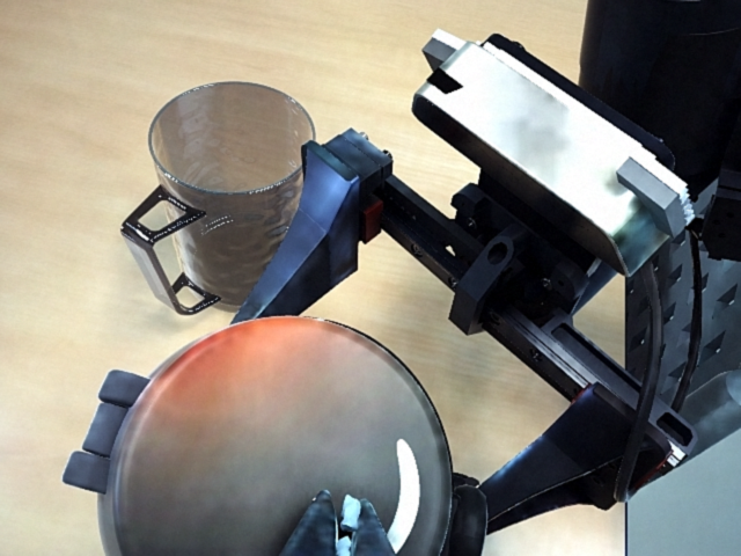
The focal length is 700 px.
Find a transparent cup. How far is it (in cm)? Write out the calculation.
Location: (210, 133)
Edges: (181, 314), (248, 82)
Apparent size = √((248 - 181)² + (314 - 82)²) = 241 px
Real size ≈ 12.3 cm
Depth = focal length × real size / apparent size = 700 × 12.3 / 241 = 35.7 cm
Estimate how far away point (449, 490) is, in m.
0.11
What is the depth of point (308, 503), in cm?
10.9
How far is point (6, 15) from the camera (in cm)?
52.5
